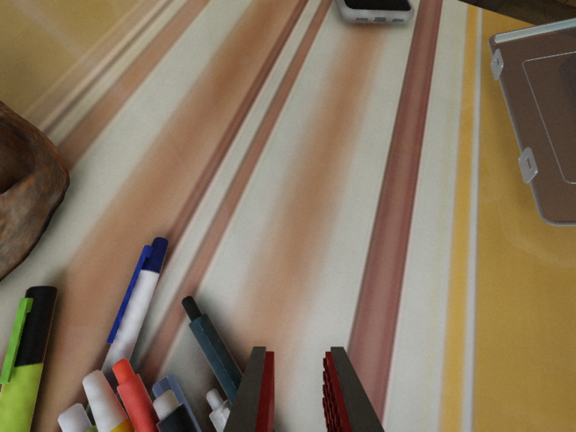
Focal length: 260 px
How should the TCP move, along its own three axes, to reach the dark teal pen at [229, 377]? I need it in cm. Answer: 3.0 cm left, 1.4 cm down and 2.1 cm forward
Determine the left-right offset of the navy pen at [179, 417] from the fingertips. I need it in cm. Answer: 4.6 cm left
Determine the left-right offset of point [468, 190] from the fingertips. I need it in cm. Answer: 12.2 cm right
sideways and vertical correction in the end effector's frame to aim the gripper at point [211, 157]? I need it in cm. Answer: 5.4 cm left and 8.9 cm up
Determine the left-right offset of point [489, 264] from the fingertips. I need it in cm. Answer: 12.1 cm right
